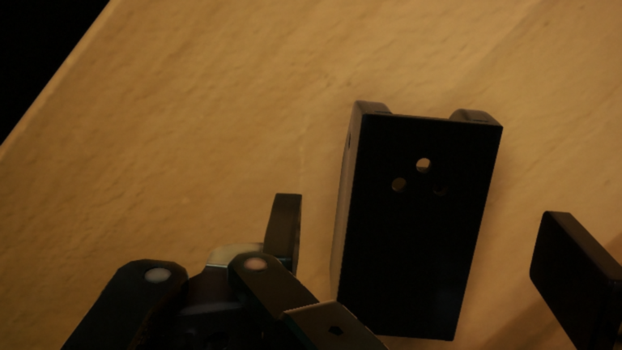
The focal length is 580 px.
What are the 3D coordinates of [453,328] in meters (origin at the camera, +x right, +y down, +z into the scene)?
(0.050, 0.054, 0.207)

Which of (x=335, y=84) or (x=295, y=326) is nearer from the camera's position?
(x=295, y=326)

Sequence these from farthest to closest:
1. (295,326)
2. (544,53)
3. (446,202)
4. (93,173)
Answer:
(93,173), (544,53), (446,202), (295,326)

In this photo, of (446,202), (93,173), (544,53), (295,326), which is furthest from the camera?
(93,173)

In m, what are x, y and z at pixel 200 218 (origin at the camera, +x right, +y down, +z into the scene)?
(-0.046, 0.018, 0.243)

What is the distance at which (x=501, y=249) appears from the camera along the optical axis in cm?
24.6

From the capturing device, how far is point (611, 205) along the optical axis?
23.8 centimetres

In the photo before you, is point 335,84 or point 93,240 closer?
point 335,84

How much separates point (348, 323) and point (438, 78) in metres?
0.15

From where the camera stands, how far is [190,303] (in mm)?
112

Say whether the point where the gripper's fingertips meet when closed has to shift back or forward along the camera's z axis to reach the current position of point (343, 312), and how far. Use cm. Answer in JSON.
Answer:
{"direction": "back", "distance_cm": 7.3}

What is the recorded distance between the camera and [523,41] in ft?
0.71

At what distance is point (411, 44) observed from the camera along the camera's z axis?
0.22m

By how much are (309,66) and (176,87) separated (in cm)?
5.2

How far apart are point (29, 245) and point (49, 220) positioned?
16 millimetres

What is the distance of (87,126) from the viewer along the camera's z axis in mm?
230

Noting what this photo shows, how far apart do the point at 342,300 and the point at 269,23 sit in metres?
0.10

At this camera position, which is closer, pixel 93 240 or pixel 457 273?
pixel 457 273

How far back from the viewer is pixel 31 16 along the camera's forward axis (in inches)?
12.75

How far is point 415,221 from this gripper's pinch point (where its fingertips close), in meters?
0.02

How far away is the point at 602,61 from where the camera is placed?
21.8 cm

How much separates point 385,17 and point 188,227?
116 mm

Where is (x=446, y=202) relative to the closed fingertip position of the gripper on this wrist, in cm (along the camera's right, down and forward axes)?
(1.4, -0.5, 2.1)

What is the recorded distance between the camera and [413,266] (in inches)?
7.81

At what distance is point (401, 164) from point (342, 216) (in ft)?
0.12

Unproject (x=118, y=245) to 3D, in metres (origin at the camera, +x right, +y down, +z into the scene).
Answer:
(-0.082, 0.030, 0.249)

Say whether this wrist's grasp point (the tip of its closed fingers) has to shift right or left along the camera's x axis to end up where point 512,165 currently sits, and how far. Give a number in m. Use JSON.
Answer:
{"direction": "right", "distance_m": 0.050}
